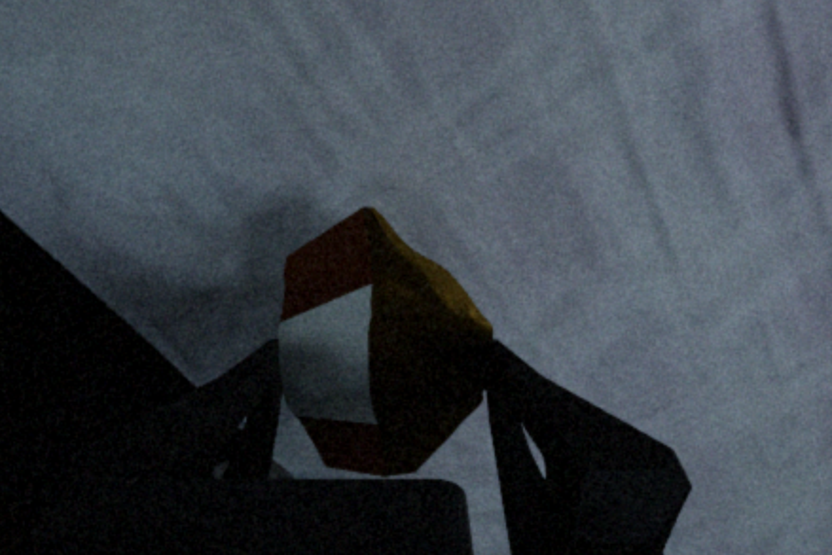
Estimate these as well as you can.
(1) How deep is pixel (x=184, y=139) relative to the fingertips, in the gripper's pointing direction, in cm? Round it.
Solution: About 7 centimetres
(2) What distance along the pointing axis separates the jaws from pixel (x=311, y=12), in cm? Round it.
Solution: About 7 centimetres
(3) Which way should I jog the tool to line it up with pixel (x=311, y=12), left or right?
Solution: Left
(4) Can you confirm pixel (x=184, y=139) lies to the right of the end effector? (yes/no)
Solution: No
